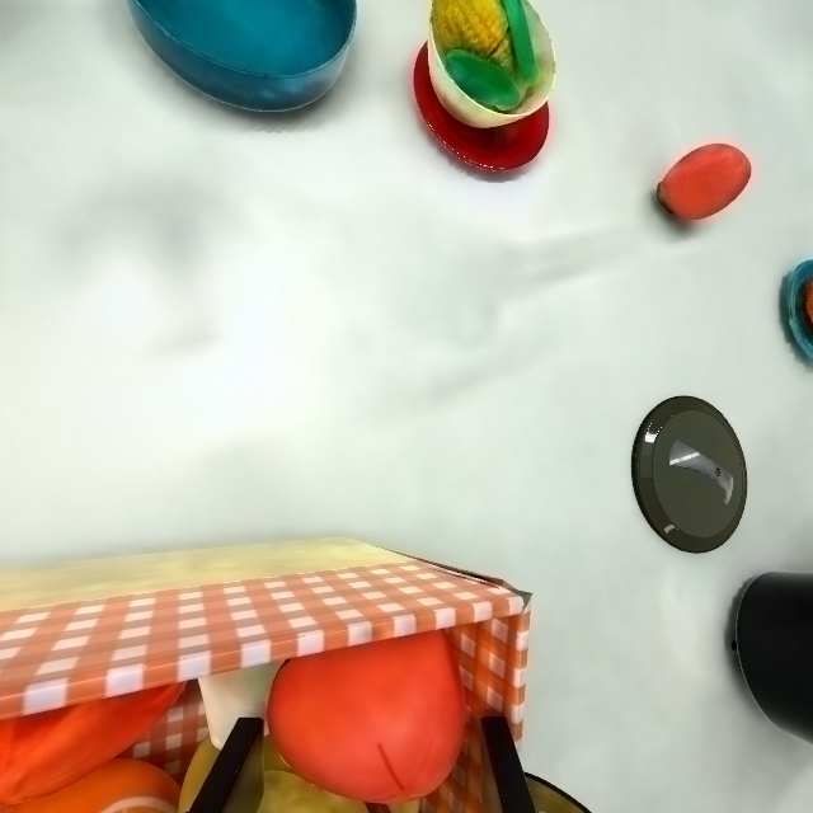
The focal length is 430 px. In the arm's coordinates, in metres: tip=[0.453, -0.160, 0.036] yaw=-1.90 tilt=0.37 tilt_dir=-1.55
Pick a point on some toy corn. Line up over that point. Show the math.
Toy corn: pixel (464, 32)
Where the gripper would land: (352, 693)
Offset right in the image ≈ 0.058 m
Offset up in the image ≈ 0.305 m
Image right, in the arm's axes = (cos(yaw), sin(yaw)) = (cos(-1.90), sin(-1.90)) = (-0.323, -0.946)
Image up, in the arm's axes = (-sin(yaw), cos(yaw)) = (0.946, -0.323)
Move = offset right * image right + offset up * image up = 0.058 * (-0.323, -0.946) + 0.305 * (0.946, -0.323) = (0.270, -0.153) m
New position = tip + move = (0.453, -0.160) + (0.270, -0.153) = (0.723, -0.313) m
Length of the move = sqrt(0.270^2 + (-0.153)^2) = 0.310 m
Already lined up (within 0.02 m)? 0.310 >= 0.02, so no
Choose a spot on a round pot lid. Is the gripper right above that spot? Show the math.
Round pot lid: pixel (673, 485)
Where the gripper would land: (352, 693)
Offset right in the image ≈ 0.235 m
Offset up in the image ≈ 0.064 m
Image right, in the arm's axes = (cos(yaw), sin(yaw)) = (cos(-1.90), sin(-1.90)) = (-0.323, -0.946)
Image up, in the arm's axes = (-sin(yaw), cos(yaw)) = (0.946, -0.323)
Move = offset right * image right + offset up * image up = 0.235 * (-0.323, -0.946) + 0.064 * (0.946, -0.323) = (-0.015, -0.243) m
New position = tip + move = (0.453, -0.160) + (-0.015, -0.243) = (0.438, -0.403) m
Length of the move = sqrt((-0.015)^2 + (-0.243)^2) = 0.243 m
Lined up (within 0.02 m)? 0.243 >= 0.02, so no
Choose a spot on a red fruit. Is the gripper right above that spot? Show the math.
Red fruit: pixel (727, 172)
Where the gripper would land: (352, 693)
Offset right in the image ≈ 0.255 m
Offset up in the image ≈ 0.274 m
Image right, in the arm's axes = (cos(yaw), sin(yaw)) = (cos(-1.90), sin(-1.90)) = (-0.323, -0.946)
Image up, in the arm's axes = (-sin(yaw), cos(yaw)) = (0.946, -0.323)
Move = offset right * image right + offset up * image up = 0.255 * (-0.323, -0.946) + 0.274 * (0.946, -0.323) = (0.177, -0.330) m
New position = tip + move = (0.453, -0.160) + (0.177, -0.330) = (0.630, -0.490) m
Length of the move = sqrt(0.177^2 + (-0.330)^2) = 0.374 m
Lined up (within 0.02 m)? 0.374 >= 0.02, so no
